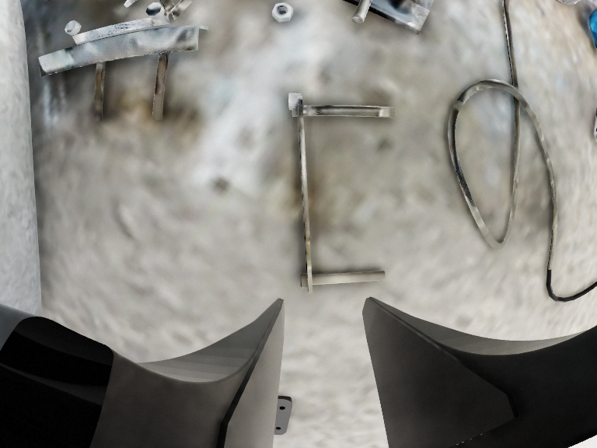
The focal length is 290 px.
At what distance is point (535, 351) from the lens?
0.03 m

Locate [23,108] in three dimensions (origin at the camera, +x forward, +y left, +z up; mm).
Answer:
(140, 221, 93)

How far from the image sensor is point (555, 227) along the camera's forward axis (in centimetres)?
21.6

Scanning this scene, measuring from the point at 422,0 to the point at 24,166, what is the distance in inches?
13.34

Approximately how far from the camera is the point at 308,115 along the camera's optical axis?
0.19 meters

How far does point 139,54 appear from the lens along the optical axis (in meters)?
0.16

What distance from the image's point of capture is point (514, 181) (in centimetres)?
20.5

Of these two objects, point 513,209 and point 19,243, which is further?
point 513,209

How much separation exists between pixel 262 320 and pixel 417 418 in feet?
0.18

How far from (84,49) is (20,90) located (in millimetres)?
66

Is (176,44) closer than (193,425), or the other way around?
(193,425)

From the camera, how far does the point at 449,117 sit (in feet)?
0.63

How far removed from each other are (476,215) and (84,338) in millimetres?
257

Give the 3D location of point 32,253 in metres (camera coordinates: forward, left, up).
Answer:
(0.169, 0.228, -0.025)

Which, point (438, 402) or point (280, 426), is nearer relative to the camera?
point (438, 402)

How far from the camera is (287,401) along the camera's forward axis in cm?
25.1

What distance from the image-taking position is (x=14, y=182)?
138mm

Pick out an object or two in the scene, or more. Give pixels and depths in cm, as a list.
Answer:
- thin metal bar (328,110): 18.4 cm
- long thin cord (457,106): 18.8 cm
- metal bracket (88,50): 14.8 cm
